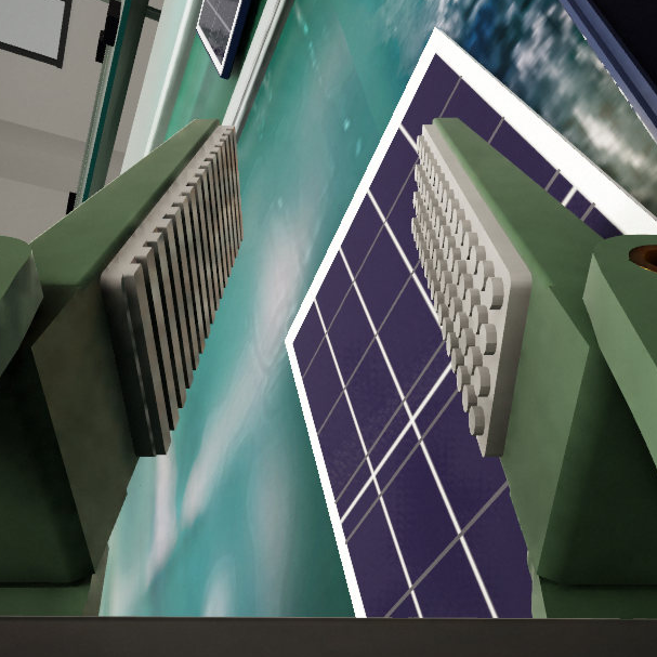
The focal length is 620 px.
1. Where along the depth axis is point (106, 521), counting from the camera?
approximately 5.9 cm
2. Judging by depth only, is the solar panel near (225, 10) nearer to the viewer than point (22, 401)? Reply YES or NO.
NO
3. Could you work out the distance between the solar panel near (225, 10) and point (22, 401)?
approximately 58.2 cm
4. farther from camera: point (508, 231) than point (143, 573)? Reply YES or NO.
NO
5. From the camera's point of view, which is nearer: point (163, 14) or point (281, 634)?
point (281, 634)
